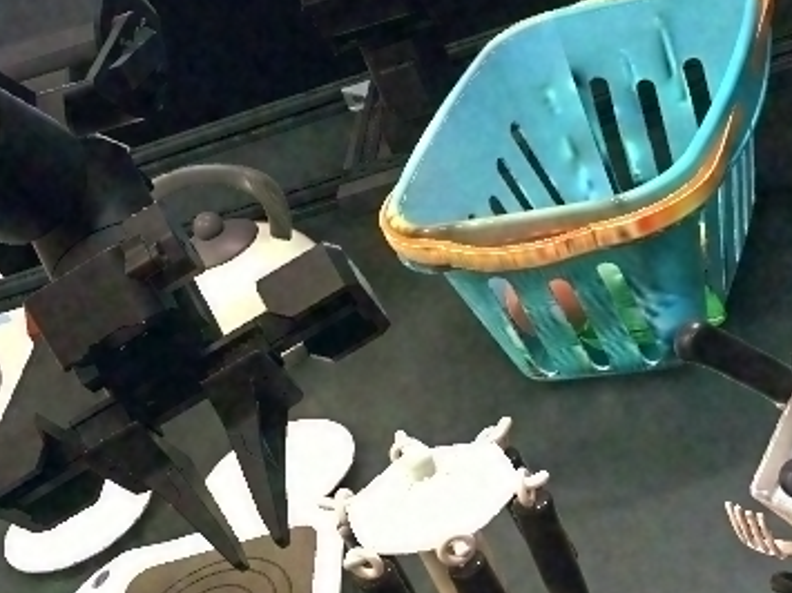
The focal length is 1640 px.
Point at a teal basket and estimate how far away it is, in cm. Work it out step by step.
Position in the image: (563, 114)
Edges: (413, 154), (753, 194)
Size in pixels = √((753 − 413)² + (194 − 154)²) = 342 px
True size ≈ 20.0 cm
Distance = focal length × true size / size in pixels = 1640 × 20.0 / 342 = 95.9 cm
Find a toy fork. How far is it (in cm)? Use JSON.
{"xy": [748, 536], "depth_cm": 64.6}
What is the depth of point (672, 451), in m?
0.851
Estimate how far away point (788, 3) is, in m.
1.204
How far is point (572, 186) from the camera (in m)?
1.040
